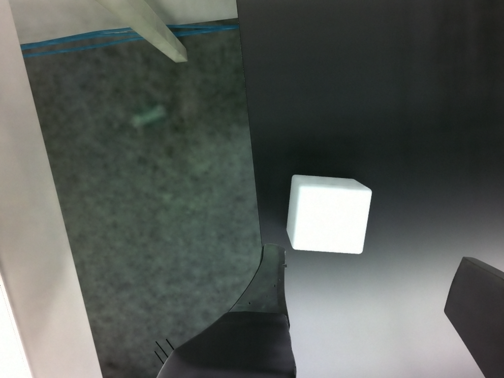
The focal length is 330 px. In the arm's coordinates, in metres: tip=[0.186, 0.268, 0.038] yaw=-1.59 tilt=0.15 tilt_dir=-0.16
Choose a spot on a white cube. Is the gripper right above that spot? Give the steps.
White cube: pixel (328, 217)
Spot straight below the gripper: (337, 238)
Offset right in the picture ≈ -0.006 m
Offset up in the picture ≈ 0.010 m
Picture right, in the arm's axes = (cos(yaw), sin(yaw)) = (cos(-1.59), sin(-1.59)) = (-0.019, -1.000)
Picture up, in the arm's axes = (-sin(yaw), cos(yaw)) = (1.000, -0.019)
Move = offset right × picture right + offset up × picture up = -0.006 × (-0.019, -1.000) + 0.010 × (1.000, -0.019) = (0.010, 0.006) m
Target = tip + move = (0.186, 0.268) + (0.010, 0.006) = (0.196, 0.274) m
Distance to move = √(0.010² + 0.006²) = 0.012 m
Lined up (within 0.02 m)? 0.012 < 0.02, so yes
